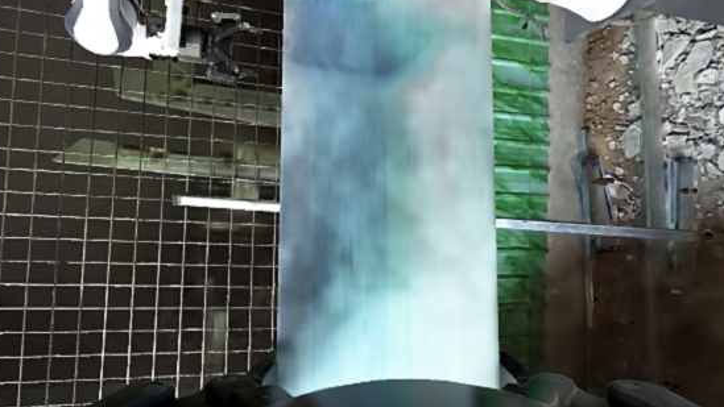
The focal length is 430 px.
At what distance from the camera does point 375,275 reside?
0.472 feet

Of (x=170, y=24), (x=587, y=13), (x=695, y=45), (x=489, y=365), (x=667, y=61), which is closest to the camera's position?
(x=489, y=365)

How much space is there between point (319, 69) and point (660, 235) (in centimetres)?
113.5

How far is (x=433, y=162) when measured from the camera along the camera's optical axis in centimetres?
14.7

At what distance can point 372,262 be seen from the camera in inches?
5.68

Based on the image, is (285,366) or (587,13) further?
(587,13)

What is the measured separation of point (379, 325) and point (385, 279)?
0.015 m

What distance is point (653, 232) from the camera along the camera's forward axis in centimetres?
100.3

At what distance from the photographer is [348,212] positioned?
14.6 centimetres

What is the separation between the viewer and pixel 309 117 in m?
0.150

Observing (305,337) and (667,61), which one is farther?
(667,61)

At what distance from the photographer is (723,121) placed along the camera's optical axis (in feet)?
3.195

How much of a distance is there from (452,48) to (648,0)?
1.988ft

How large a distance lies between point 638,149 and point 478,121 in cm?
134.0

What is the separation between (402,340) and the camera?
141 mm

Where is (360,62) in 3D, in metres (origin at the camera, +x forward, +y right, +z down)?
(0.151, 0.000, -0.050)

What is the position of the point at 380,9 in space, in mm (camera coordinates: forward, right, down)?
(153, 7, -69)

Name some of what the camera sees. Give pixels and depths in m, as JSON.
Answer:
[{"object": "concrete rubble", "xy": [690, 77], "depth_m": 1.045}, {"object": "long silver bar", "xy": [586, 227], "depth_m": 1.018}]
